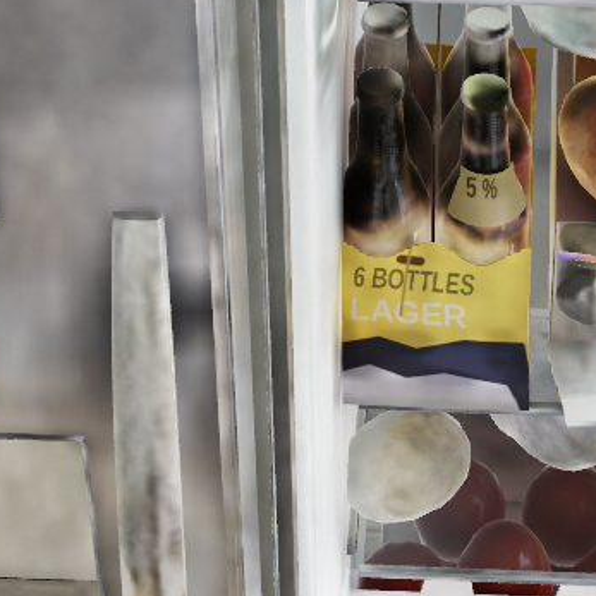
1. Give me the depth of point column 394, row 586.
2.04 metres
2. Give me the depth of point column 59, row 160.
1.36 metres
3. Give me the depth of point column 550, row 320.
1.80 metres
4. Give me the depth of point column 440, row 79.
1.80 metres
5. Give me the depth of point column 418, row 98.
1.78 metres
6. Give me the depth of point column 115, row 169.
1.36 metres
